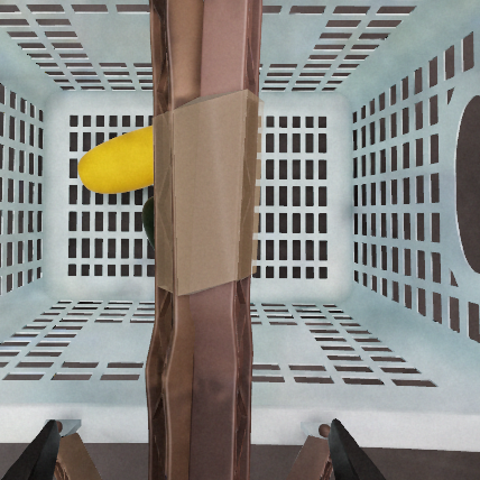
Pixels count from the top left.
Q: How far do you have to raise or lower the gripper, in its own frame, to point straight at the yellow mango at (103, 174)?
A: down: 3.5cm
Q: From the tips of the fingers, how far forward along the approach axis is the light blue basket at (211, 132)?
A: about 2.2cm
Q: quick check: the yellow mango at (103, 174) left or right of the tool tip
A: left
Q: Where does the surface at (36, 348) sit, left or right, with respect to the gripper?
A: left
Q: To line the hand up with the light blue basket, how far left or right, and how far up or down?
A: right: 0.4cm, up: 8.1cm
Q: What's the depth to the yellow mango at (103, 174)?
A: about 35.4cm
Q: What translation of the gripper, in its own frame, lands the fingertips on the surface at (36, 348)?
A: left: 11.9cm, down: 12.0cm, forward: 13.3cm
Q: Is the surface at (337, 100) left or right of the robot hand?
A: right
